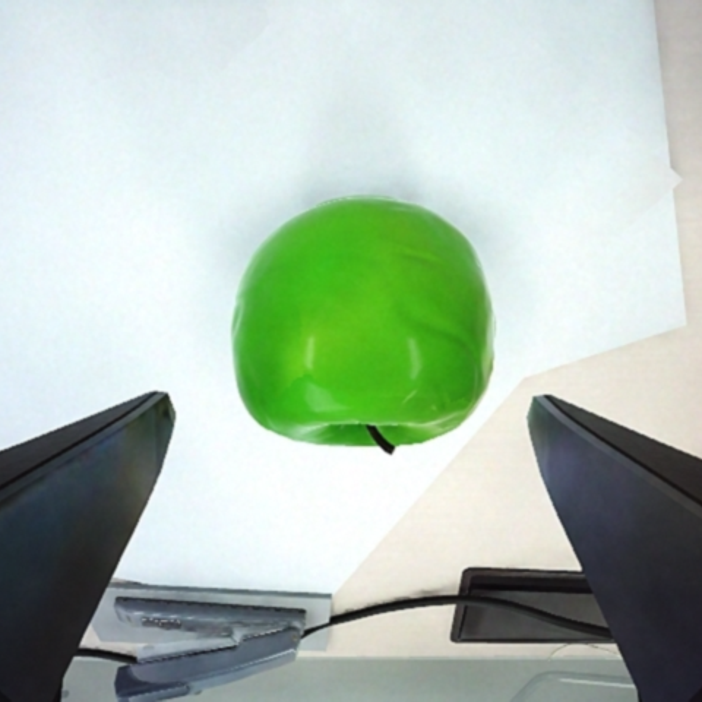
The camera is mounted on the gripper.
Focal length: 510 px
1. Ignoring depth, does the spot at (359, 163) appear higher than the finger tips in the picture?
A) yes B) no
A) yes
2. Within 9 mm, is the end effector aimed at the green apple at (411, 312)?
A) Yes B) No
B) No
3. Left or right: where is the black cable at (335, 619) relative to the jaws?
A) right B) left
B) left
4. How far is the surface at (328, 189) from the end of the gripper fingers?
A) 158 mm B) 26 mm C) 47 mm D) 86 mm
D) 86 mm
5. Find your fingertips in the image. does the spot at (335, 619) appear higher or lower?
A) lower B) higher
A) lower
